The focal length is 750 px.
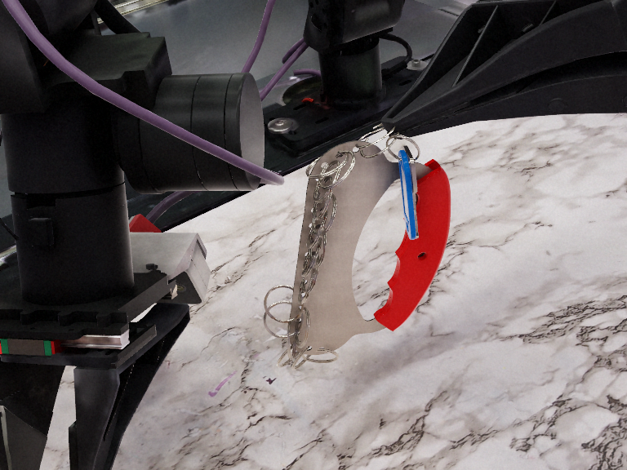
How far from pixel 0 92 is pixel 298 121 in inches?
18.01

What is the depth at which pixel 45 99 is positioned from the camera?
326 mm

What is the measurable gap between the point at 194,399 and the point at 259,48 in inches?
13.55

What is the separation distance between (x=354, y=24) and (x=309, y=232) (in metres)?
0.35

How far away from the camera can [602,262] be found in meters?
0.57

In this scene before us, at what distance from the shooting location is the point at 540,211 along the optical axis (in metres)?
0.63

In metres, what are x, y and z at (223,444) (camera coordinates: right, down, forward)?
(-0.058, 0.133, 0.476)

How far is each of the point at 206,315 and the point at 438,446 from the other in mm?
208

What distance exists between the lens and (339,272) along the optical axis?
42.6 centimetres

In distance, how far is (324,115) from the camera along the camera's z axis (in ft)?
2.50

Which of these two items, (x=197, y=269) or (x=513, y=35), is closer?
(x=513, y=35)

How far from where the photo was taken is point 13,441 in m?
0.37

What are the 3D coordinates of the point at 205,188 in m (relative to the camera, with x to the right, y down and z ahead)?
(-0.053, -0.023, 0.365)

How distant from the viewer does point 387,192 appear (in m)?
0.68

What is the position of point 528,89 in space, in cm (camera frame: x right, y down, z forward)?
(10.0, -6.8, 34.6)

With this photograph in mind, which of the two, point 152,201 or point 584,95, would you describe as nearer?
point 584,95

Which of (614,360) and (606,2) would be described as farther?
(614,360)

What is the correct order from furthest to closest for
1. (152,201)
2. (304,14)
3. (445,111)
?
1. (304,14)
2. (152,201)
3. (445,111)

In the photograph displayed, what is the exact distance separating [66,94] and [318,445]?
0.859 ft

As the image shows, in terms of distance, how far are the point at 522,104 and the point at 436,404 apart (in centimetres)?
21.7

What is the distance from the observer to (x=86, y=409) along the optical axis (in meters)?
0.35

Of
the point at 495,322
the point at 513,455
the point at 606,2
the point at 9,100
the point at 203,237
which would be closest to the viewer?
the point at 606,2

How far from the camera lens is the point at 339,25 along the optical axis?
2.256ft
